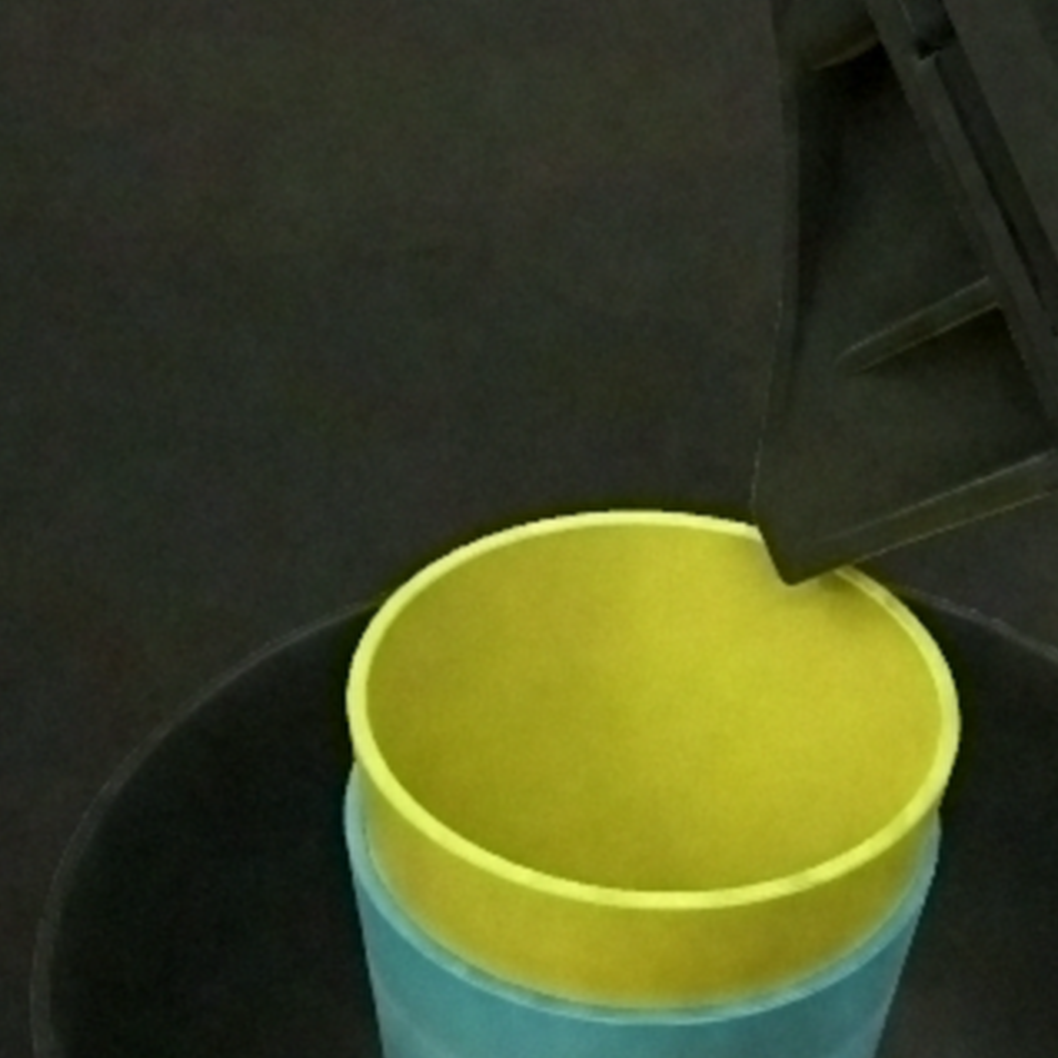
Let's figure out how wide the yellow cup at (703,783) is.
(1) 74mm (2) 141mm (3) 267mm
(1) 74mm

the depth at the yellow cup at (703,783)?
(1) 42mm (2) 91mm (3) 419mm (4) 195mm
(3) 419mm

